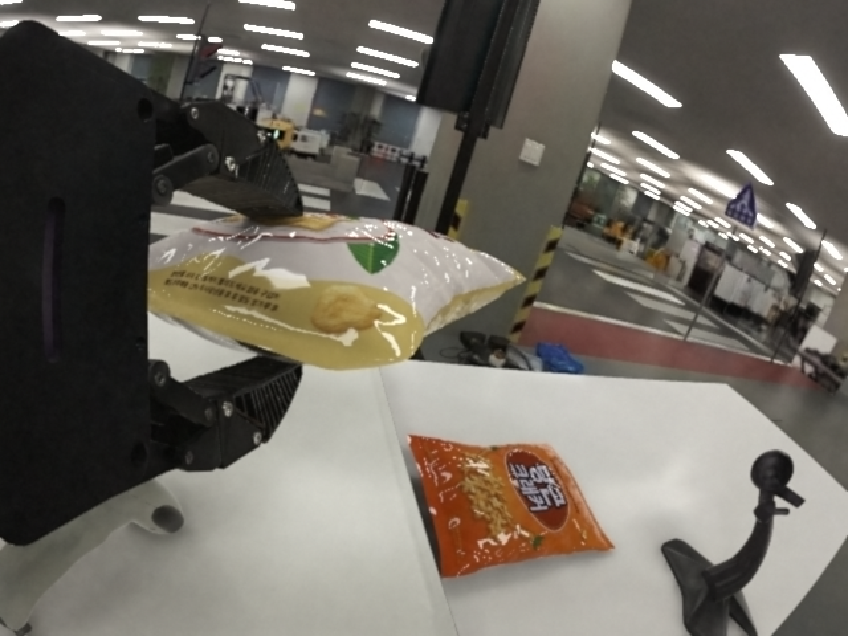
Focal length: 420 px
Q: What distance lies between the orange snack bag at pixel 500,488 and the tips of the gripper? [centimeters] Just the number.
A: 29.0
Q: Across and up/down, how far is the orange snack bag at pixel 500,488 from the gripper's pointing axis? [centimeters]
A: right by 12.1 / down by 18.8
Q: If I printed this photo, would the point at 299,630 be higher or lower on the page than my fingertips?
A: lower
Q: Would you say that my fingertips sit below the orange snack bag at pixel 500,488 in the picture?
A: no
